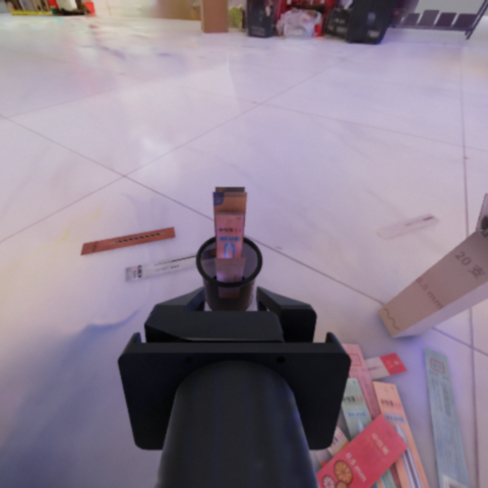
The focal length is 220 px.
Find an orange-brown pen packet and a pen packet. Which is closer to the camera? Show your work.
Orange-brown pen packet: at (86, 249), depth ≈ 43.7 cm
Pen packet: at (225, 272), depth ≈ 25.6 cm
Depths: 25.6 < 43.7
Closer to the camera: pen packet
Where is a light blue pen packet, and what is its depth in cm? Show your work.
Location: (441, 414)
Edges: (432, 419), (457, 416)
Apparent span = √((457 − 432)² + (419 − 416)²) = 25 px
Real span ≈ 3.2 cm
Distance = focal length × real span ÷ apparent span = 220 × 3.2 ÷ 25 = 28.2 cm
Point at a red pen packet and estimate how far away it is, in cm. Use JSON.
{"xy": [347, 471], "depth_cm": 22.3}
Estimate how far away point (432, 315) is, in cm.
26.8
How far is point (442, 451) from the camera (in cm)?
24.2
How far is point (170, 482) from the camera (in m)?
0.063
